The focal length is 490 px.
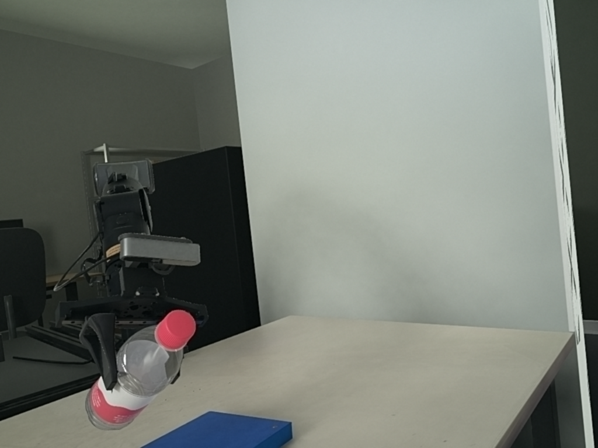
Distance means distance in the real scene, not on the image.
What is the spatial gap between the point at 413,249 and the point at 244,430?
65.6cm

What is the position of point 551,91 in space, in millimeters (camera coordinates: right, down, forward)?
(480, -251, 932)

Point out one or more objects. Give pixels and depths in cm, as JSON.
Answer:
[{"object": "water bottle", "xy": [146, 374], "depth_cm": 46.7}]

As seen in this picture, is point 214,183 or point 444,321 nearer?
point 444,321

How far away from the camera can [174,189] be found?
62.21 inches

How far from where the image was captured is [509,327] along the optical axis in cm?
102.3

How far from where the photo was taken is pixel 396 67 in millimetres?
1130

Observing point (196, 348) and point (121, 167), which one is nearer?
point (121, 167)

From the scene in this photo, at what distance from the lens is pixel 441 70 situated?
106.6 cm

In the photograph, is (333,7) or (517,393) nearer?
(517,393)

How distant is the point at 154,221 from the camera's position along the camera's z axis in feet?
5.44

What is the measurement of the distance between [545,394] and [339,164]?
67.8 centimetres

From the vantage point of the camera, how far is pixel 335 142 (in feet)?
4.10

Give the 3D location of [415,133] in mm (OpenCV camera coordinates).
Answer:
(265, -205, 1115)

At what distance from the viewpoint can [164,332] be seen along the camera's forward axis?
1.452 feet

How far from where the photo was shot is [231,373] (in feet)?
2.99

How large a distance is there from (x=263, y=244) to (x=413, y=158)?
524 mm

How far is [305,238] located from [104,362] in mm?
870
